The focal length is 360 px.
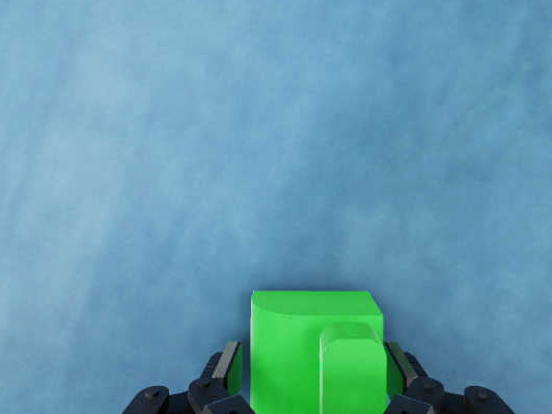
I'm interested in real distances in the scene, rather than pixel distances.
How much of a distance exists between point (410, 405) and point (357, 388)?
0.027 metres

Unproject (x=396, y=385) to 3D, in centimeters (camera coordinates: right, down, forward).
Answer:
(5.4, 8.2, 16.0)

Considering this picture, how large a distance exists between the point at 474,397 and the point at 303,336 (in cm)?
7.0

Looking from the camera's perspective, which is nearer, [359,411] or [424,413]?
[424,413]

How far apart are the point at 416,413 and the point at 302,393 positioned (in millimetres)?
60

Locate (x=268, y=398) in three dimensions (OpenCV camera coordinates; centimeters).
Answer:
(-0.3, 9.1, 17.1)

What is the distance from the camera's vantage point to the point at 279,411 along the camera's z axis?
0.551 ft

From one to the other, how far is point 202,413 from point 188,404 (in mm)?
17

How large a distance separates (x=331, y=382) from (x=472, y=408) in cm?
5.2

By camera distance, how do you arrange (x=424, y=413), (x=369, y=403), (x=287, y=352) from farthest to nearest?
(x=287, y=352) → (x=369, y=403) → (x=424, y=413)

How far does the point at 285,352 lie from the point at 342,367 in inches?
1.19

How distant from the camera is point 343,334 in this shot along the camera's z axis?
14.8 centimetres

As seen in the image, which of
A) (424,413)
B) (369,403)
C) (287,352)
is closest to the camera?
(424,413)

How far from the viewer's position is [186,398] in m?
0.148

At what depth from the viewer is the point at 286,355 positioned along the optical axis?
16.5 centimetres

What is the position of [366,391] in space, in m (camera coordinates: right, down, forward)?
(0.037, 0.076, 0.144)

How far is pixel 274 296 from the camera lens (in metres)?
0.191

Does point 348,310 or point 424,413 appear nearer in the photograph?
point 424,413

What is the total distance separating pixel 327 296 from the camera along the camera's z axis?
0.190m

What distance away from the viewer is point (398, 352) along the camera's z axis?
17.2 centimetres

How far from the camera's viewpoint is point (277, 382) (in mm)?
168

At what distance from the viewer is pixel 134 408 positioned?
135mm

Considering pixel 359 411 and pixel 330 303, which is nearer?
pixel 359 411
